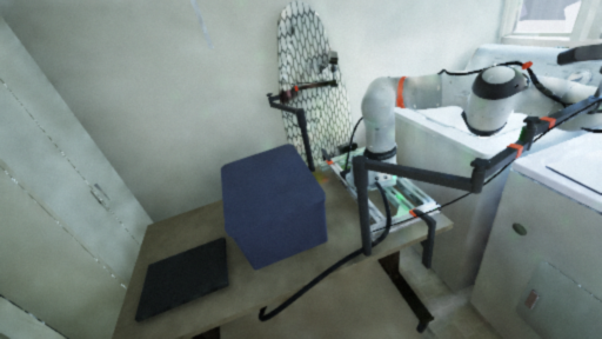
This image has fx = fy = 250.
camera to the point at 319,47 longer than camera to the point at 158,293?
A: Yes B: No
A
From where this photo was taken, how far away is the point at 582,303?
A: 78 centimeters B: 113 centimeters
A
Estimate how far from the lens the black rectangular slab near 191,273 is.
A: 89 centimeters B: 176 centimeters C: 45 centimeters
A
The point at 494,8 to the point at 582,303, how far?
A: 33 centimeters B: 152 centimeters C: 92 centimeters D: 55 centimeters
B
